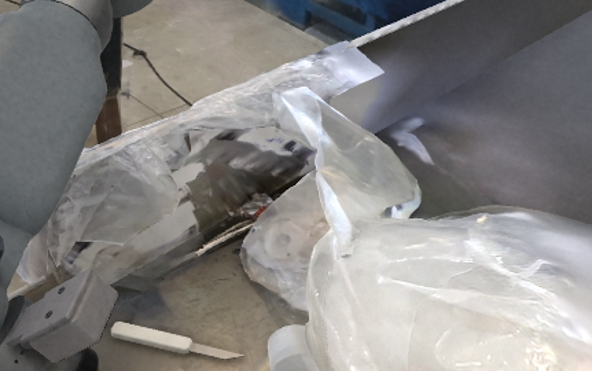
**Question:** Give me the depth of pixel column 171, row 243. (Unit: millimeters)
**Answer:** 878 millimetres

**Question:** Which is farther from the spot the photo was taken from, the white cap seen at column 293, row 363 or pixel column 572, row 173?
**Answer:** pixel column 572, row 173

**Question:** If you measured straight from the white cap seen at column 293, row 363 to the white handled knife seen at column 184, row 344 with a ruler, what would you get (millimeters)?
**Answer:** 128 millimetres

